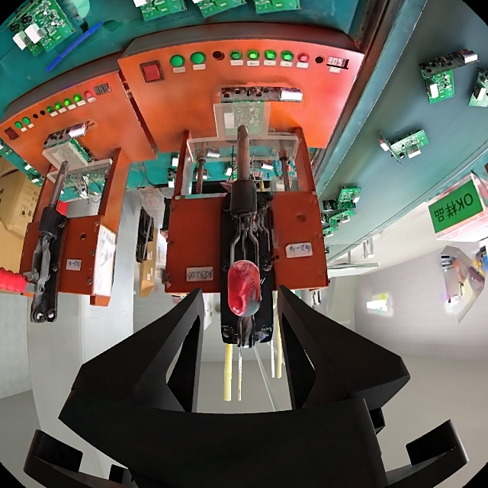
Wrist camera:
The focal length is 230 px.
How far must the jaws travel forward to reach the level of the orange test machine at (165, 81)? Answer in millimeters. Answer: 209mm from the fingertips.
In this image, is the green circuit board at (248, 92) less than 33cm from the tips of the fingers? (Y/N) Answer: Y.
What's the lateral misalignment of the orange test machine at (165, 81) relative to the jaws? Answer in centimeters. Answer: Roughly 9.4cm left.
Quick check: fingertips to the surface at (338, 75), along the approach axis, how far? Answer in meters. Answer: Around 0.202m to go.
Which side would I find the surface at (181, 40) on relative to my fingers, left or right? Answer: For the surface at (181, 40), it's left.
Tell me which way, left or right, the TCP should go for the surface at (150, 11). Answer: Easy: left.
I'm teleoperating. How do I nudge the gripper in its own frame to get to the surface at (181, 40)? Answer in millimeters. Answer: Go 67mm left, 205mm up and 188mm forward.
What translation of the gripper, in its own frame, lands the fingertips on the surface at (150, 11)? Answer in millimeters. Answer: You'd move 111mm left, 262mm up and 191mm forward.
